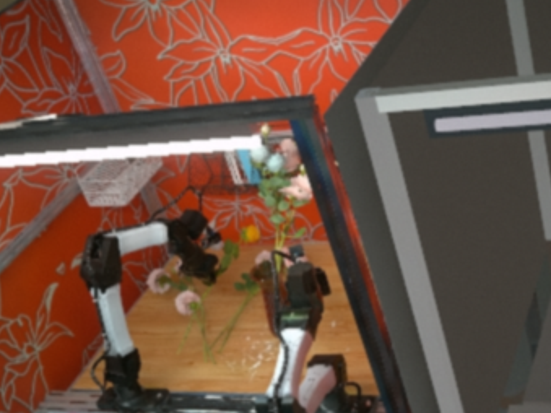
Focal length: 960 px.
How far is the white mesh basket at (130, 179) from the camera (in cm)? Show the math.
Physical size ≈ 21.0 cm
Opposite edges: (79, 185), (150, 178)
Size in the image = √((150 − 79)² + (185 − 178)²) = 71 px
Depth = focal length × physical size ÷ size in the image = 960 × 21.0 ÷ 71 = 283.9 cm
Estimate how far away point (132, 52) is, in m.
2.855
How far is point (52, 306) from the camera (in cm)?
276.0
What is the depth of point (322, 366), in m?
2.285
